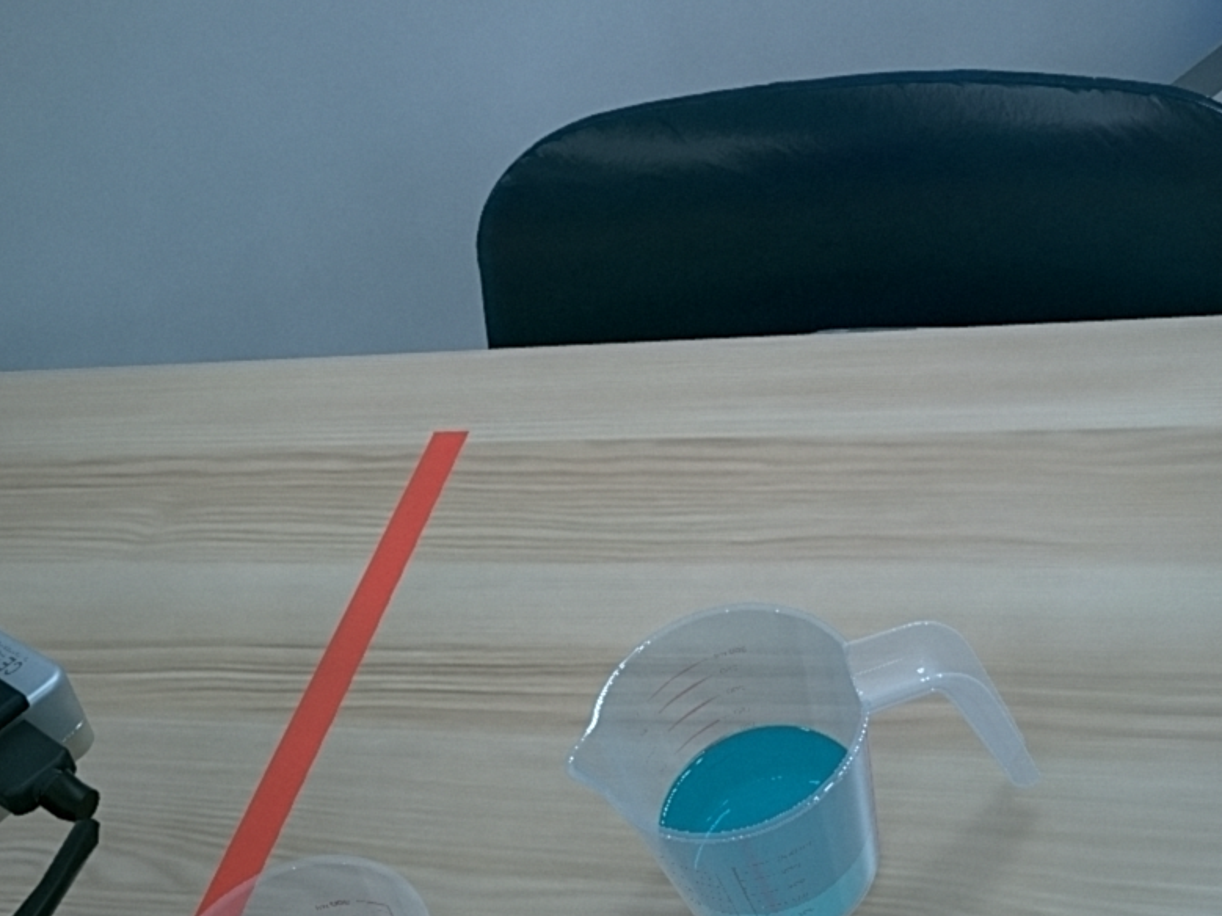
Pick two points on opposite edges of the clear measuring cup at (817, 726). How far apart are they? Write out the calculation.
Real size ≈ 12.4 cm
Edge pixels: (648, 848), (955, 629)
Size in the image = sqrt((955 - 648)^2 + (848 - 629)^2) = 377 px
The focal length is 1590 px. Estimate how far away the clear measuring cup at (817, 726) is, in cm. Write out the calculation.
Distance from the camera = focal length * real size / size in the image = 1590 * 12.4 / 377 = 52.3 cm
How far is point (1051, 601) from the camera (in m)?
0.635
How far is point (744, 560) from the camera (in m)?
0.691
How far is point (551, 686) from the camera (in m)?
0.663
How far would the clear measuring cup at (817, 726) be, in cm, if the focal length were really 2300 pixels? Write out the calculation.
Distance from the camera = focal length * real size / size in the image = 2300 * 12.4 / 377 = 75.6 cm
